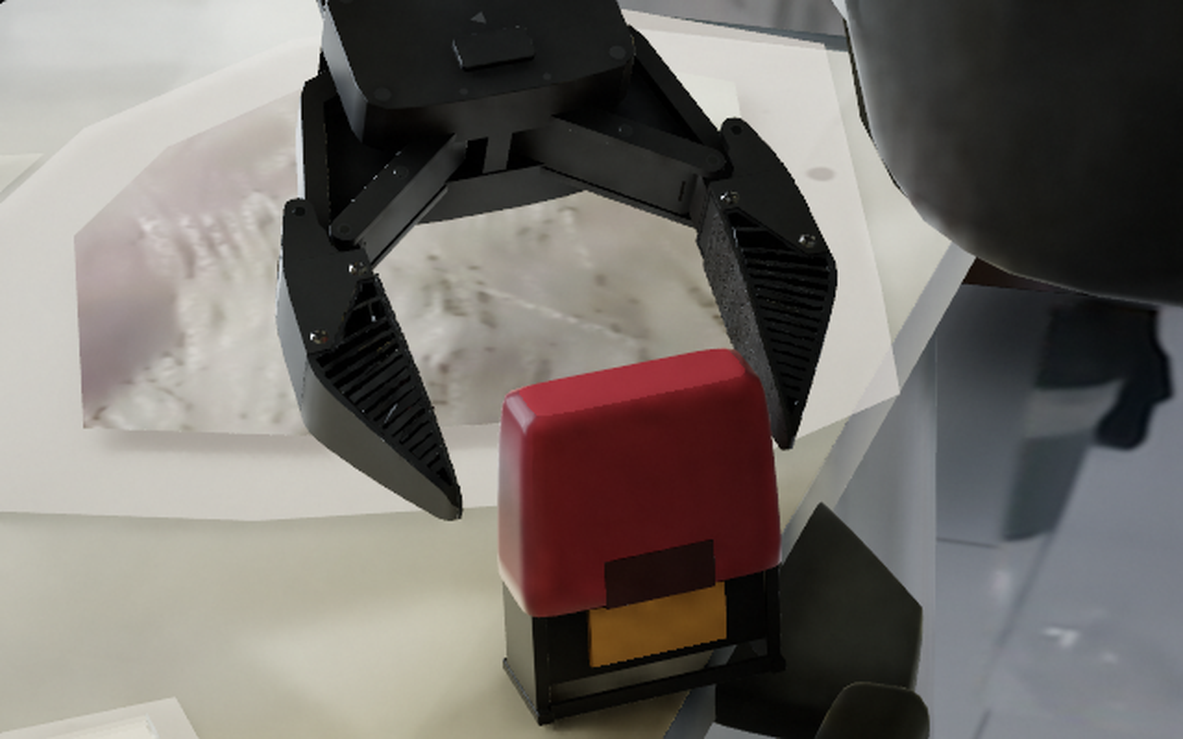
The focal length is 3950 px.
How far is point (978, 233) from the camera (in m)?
0.910
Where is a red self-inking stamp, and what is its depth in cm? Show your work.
Location: (638, 514)
Endpoints: (618, 367), (653, 698)
Apparent size = √((653 − 618)² + (698 − 367)²) = 333 px
Physical size ≈ 9.1 cm
Depth = focal length × physical size ÷ apparent size = 3950 × 9.1 ÷ 333 = 107.9 cm
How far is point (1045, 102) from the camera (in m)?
0.861
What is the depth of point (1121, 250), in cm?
88.7
